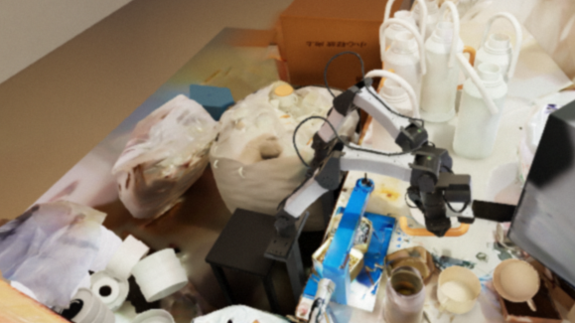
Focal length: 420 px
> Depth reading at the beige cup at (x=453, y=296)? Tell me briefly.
Its depth is about 114cm.
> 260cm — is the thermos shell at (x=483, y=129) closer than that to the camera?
yes
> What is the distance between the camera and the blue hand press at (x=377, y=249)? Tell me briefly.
Maybe 129cm.
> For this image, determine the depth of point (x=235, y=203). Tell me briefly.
Approximately 207cm.
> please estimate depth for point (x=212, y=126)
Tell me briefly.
Roughly 210cm from the viewpoint.
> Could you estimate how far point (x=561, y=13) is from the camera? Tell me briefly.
195cm or so.
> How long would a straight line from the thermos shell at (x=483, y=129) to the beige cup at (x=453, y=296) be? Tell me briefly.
About 61cm, straight-line.
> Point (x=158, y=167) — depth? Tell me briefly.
201cm.
